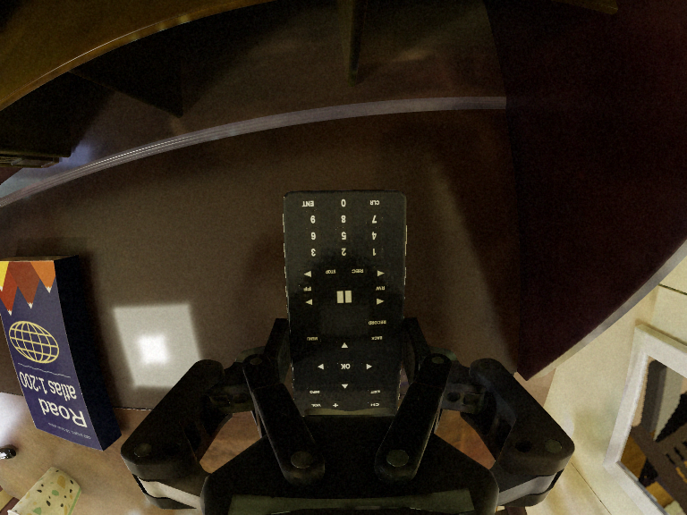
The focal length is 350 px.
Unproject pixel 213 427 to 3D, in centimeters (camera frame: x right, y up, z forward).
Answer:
(-5.2, -6.8, 12.2)

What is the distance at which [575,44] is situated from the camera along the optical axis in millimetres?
130

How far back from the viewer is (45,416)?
24.4 centimetres

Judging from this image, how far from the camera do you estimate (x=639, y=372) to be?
494 millimetres

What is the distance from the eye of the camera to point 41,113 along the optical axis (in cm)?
18.5

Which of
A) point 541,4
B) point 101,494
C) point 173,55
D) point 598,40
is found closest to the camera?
point 598,40

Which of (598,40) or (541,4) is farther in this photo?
(541,4)

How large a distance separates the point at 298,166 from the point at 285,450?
193 mm

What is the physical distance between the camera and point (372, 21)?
0.701 ft

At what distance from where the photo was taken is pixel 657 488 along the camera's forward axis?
0.377 metres

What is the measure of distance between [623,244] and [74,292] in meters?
0.389

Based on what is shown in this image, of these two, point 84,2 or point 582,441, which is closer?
point 84,2

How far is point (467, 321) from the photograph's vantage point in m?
0.258

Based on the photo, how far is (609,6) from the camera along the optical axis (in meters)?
0.091

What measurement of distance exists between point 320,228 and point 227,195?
4.55 inches

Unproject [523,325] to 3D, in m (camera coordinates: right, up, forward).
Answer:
(0.146, -0.055, 0.252)

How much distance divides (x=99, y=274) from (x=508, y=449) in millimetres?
311
